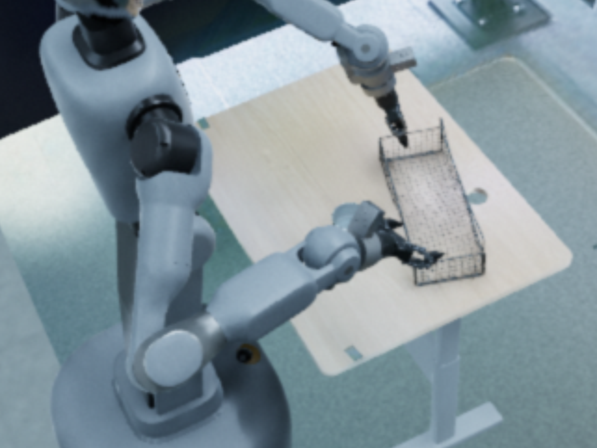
Q1. Which lies at the greater depth: the point at (305, 279) or the point at (359, 116)? Tell me briefly.
A1. the point at (359, 116)

Q2. Which lies at the greater depth: the point at (142, 302) or the point at (406, 103)? Tell me briefly.
A2. the point at (406, 103)

Q3. Which lies at the greater depth: the point at (402, 153) or the point at (168, 229)? Tell me briefly.
A3. the point at (402, 153)

Q4. Report the point-to-point distance between the point at (142, 302) and the point at (172, 294). Tell me briefly.
A4. Estimated: 0.05 meters.

Q5. distance from the point at (305, 279) to the point at (406, 103)? Tell me briefly.
A5. approx 1.00 meters

Q6. Tell me the distance from the viewpoint to the point at (172, 294). Answer in a sentence.
A6. That's 1.80 meters.

